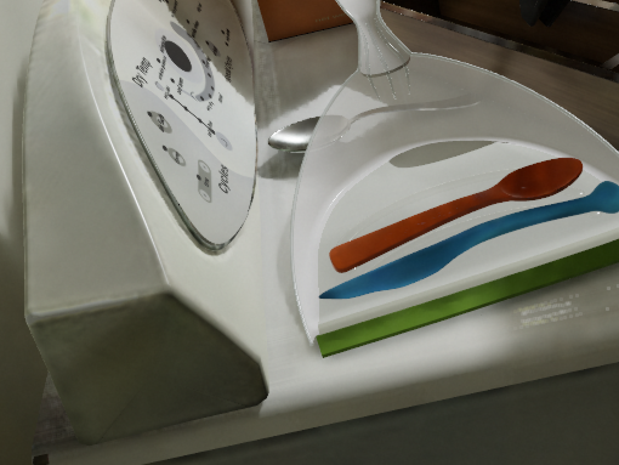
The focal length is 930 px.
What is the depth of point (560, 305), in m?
0.47
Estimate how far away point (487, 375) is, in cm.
45.8
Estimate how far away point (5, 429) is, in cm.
96.9
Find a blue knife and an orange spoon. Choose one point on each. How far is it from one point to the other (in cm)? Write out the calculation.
Blue knife: at (425, 257), depth ≈ 52.3 cm
Orange spoon: at (382, 239), depth ≈ 54.2 cm
Gap in the image plane ≈ 2.3 cm
Depth gap = 54.2 − 52.3 = 1.9 cm
Distance = √(gap in the image plane² + depth gap²) = √(2.3² + 1.9²) = 3.0 cm
